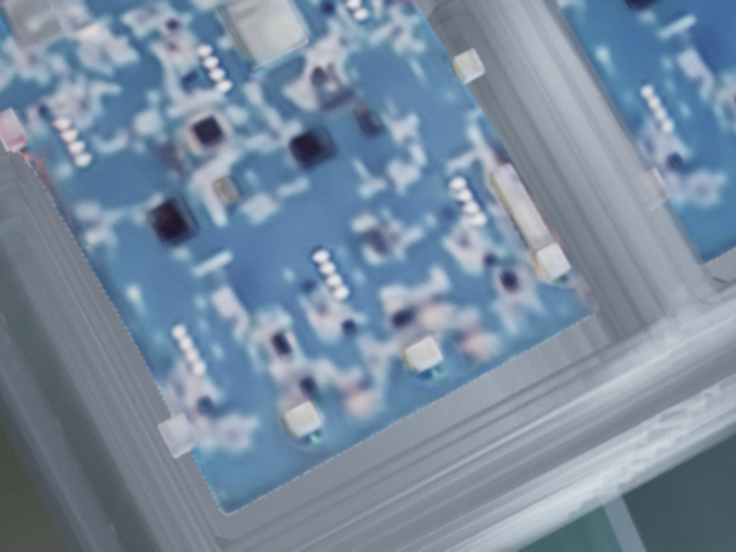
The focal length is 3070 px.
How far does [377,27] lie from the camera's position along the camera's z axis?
2.596 feet

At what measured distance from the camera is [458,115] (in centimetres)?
78.8

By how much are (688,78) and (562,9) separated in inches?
1.46

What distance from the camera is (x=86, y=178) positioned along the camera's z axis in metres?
0.777

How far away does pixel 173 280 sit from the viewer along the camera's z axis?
773mm

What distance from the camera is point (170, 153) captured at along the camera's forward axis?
0.780 m

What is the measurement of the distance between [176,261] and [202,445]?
0.155 feet

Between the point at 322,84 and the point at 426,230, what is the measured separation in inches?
1.81

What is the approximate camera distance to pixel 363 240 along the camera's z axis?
2.557ft

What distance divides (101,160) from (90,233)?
0.063 ft

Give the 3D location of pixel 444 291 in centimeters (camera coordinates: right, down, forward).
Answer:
(1.9, 0.4, 77.8)

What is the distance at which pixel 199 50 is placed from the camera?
0.786 m

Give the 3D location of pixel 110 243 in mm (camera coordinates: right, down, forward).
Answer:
(-65, -8, 774)

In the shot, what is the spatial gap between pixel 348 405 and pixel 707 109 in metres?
0.122

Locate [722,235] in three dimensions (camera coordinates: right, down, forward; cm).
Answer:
(9.1, -1.0, 78.7)

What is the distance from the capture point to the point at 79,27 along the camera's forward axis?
2.574 ft

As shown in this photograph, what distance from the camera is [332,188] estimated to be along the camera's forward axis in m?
0.781

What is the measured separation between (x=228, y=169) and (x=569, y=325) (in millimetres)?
95
